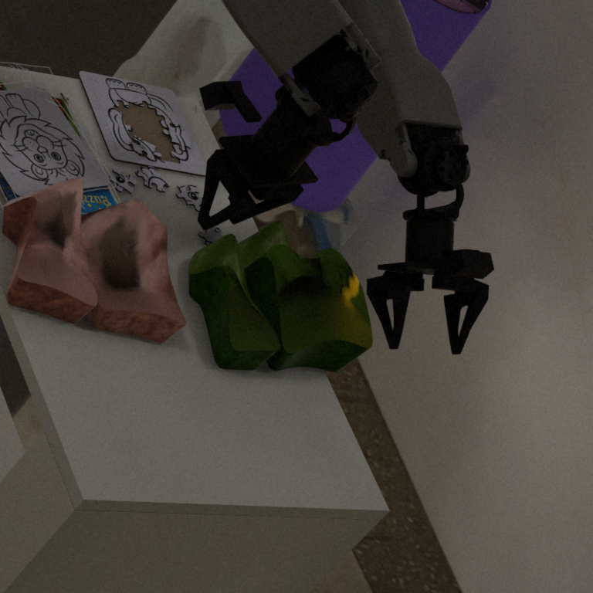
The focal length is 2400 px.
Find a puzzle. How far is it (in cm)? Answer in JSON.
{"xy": [28, 139], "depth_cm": 243.1}
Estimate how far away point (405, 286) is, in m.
2.806
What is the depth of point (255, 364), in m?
2.412
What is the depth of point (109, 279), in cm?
234.5
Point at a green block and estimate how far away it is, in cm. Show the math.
Pixel: (244, 321)
Endpoints: (203, 248), (254, 369)
Size in the image = sqrt((254 - 203)**2 + (369 - 248)**2) = 131 px
True size ~ 14.1 cm
Distance from the camera = focal length * true size / size in the image = 2400 * 14.1 / 131 = 258.3 cm
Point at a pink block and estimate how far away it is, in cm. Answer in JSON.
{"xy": [116, 229], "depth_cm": 238.9}
